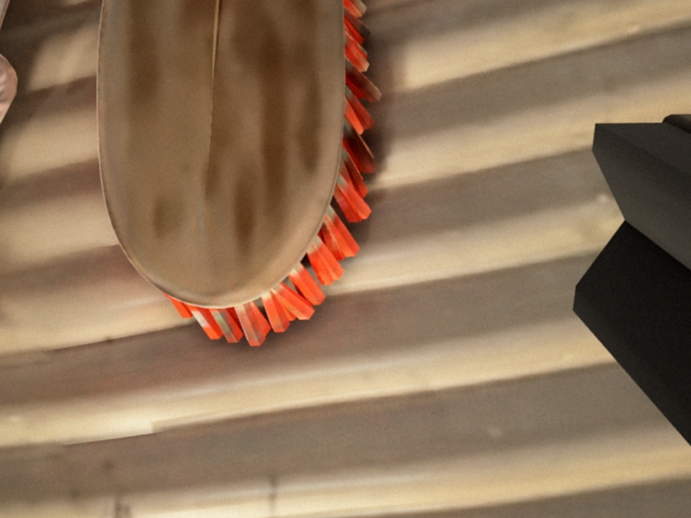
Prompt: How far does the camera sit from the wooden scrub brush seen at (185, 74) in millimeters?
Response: 213

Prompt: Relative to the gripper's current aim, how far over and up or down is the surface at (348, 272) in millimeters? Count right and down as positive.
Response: [30, 58]

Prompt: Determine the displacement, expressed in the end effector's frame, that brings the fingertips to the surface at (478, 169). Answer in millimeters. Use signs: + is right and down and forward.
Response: [65, 31, 124]

